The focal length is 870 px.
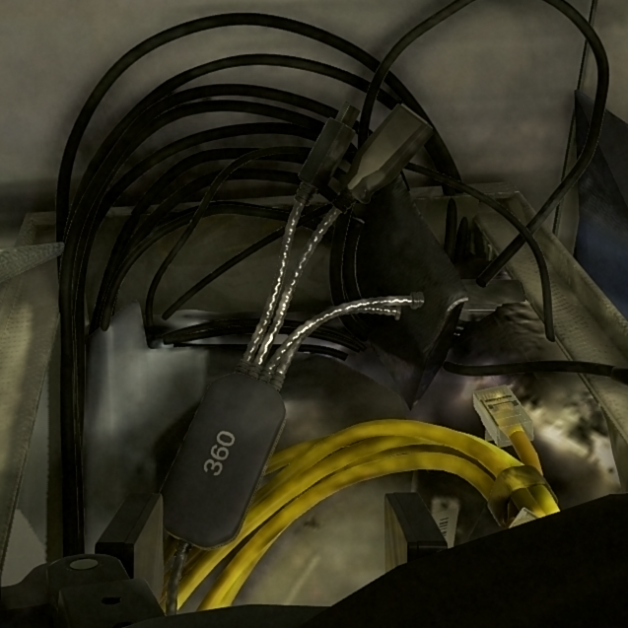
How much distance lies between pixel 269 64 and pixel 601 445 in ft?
0.608

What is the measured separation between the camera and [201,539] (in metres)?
0.277

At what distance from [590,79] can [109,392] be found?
23.5cm

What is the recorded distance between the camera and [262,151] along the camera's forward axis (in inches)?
12.65

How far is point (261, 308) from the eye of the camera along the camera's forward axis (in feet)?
1.247

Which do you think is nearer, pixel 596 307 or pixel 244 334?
pixel 596 307

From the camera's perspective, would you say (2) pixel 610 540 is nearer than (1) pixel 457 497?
Yes

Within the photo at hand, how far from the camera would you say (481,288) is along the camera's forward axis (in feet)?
1.047

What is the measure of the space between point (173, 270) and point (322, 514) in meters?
0.118

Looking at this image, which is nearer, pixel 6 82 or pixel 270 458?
pixel 270 458

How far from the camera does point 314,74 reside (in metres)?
0.344

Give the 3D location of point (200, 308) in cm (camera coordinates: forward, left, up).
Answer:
(37.5, 4.9, 0.3)

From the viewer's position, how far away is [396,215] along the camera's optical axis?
34.1 centimetres

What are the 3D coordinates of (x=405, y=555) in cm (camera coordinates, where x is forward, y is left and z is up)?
(15.9, -1.6, -4.3)

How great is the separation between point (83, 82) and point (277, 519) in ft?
0.586

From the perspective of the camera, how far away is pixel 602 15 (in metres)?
0.352

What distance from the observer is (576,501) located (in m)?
0.270
